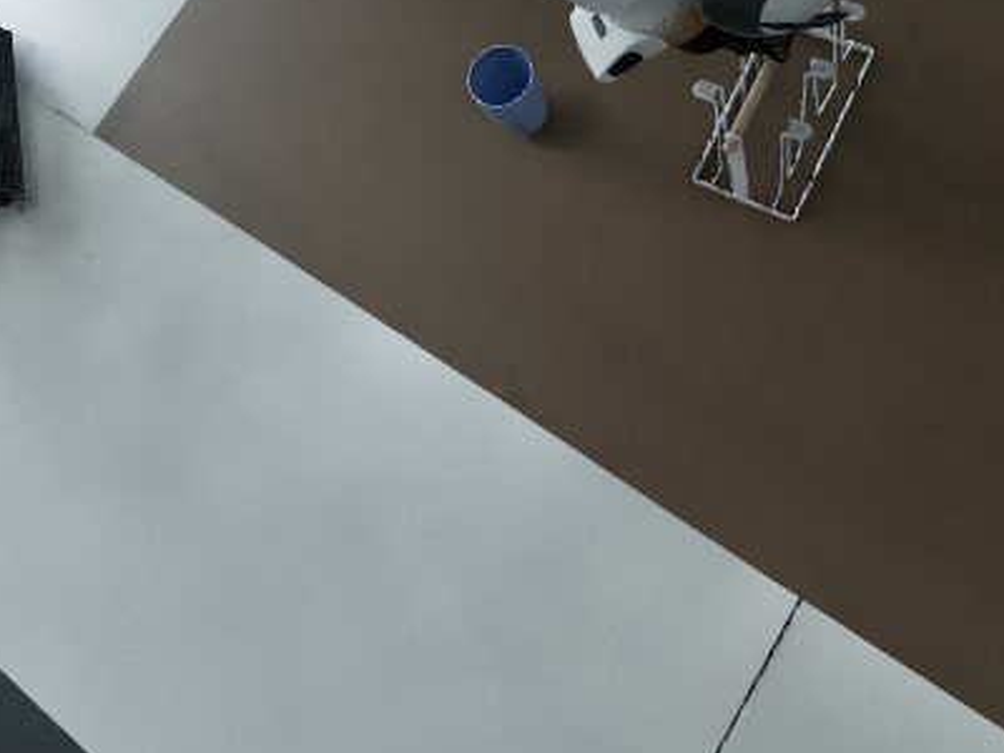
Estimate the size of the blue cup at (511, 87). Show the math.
Actual size ≈ 10.7 cm
Edge pixels: (479, 55), (544, 120)
Size in the image = sqrt((544 - 479)^2 + (120 - 55)^2) = 92 px
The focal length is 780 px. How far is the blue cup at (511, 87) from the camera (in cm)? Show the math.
Distance = focal length * actual size / size in the image = 780 * 10.7 / 92 = 90.7 cm
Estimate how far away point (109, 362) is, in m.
1.034
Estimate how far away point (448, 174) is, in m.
1.004
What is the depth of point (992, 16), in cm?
92.0
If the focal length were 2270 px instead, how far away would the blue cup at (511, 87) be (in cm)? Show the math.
Distance = focal length * actual size / size in the image = 2270 * 10.7 / 92 = 264.0 cm
